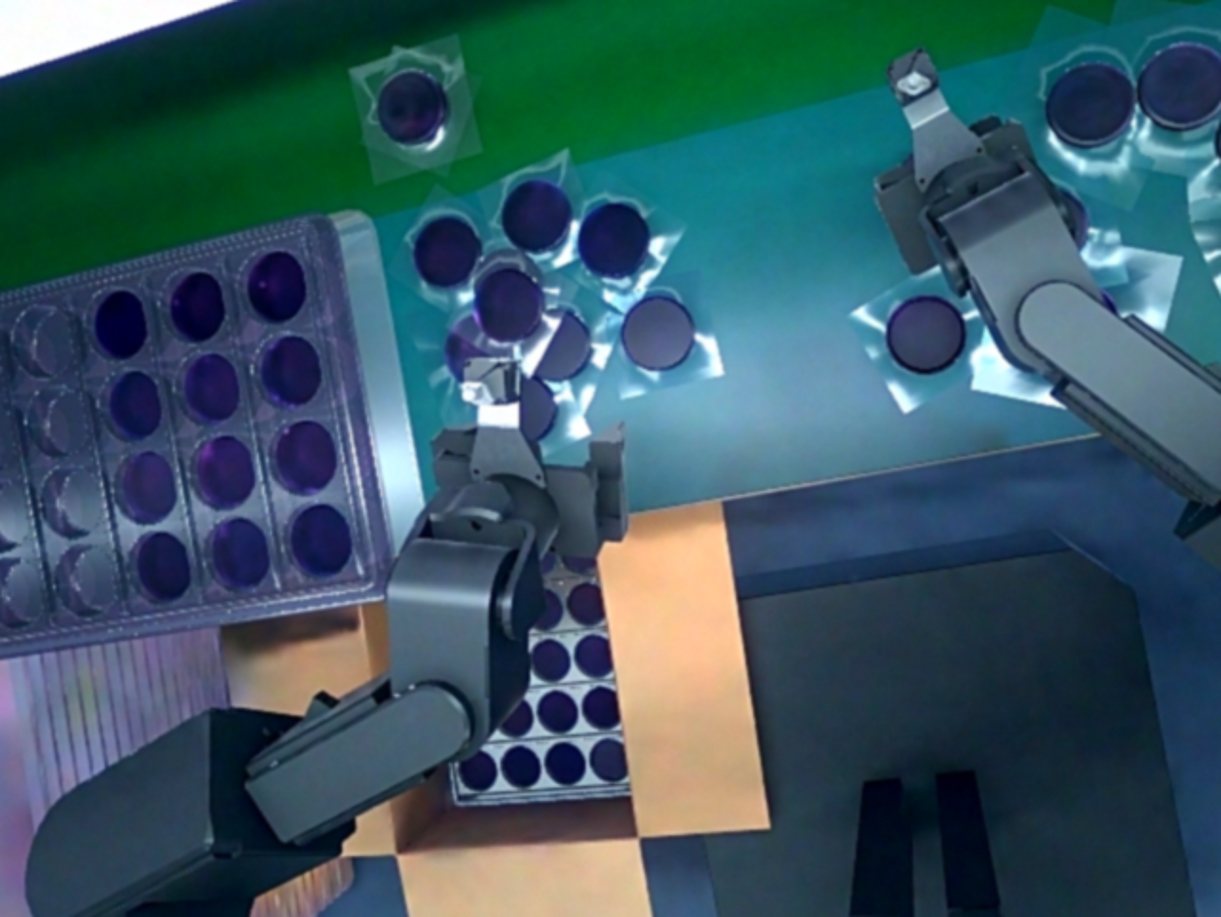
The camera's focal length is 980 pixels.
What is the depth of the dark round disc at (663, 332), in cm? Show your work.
Actual span ≈ 8.9 cm
Edge pixels: (608, 345), (711, 321)
Apparent span = √((711 - 608)² + (345 - 321)²) = 106 px
Depth = focal length · actual span / apparent span = 980 · 8.9 / 106 = 82.3 cm
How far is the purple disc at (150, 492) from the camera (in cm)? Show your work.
Actual span ≈ 6.1 cm
Edge pixels: (150, 451), (150, 519)
Apparent span = 519 - 451 = 68 px
Depth = focal length · actual span / apparent span = 980 · 6.1 / 68 = 87.9 cm
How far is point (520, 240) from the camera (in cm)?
83.0
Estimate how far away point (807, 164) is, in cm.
78.8
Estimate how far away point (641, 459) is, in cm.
82.6
